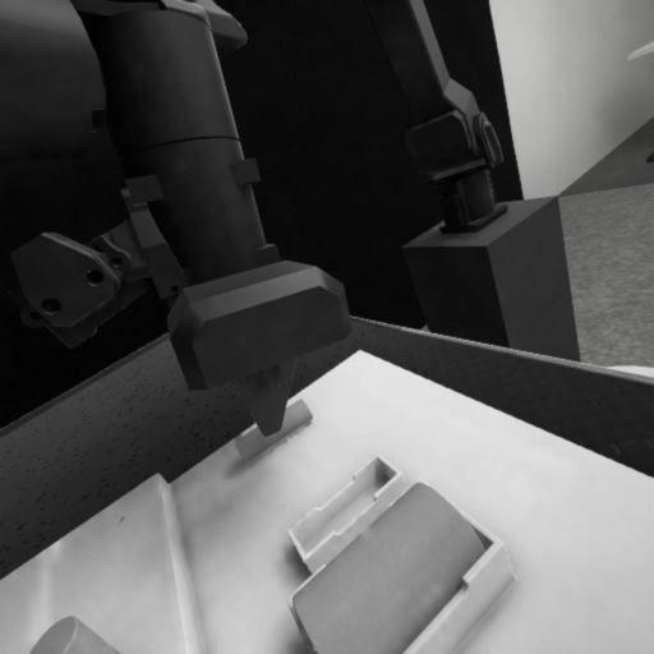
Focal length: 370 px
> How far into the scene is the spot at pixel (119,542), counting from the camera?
19.6 cm from the camera.
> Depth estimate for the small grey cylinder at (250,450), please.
Maybe 22.7 cm.
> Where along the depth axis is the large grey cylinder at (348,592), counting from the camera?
The camera is 11.0 cm from the large grey cylinder at (348,592).
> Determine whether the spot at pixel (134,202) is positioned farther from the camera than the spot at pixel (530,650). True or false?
true
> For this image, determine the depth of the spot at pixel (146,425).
Maybe 34.9 cm.
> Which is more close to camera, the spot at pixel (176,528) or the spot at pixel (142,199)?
The spot at pixel (142,199) is closer to the camera.
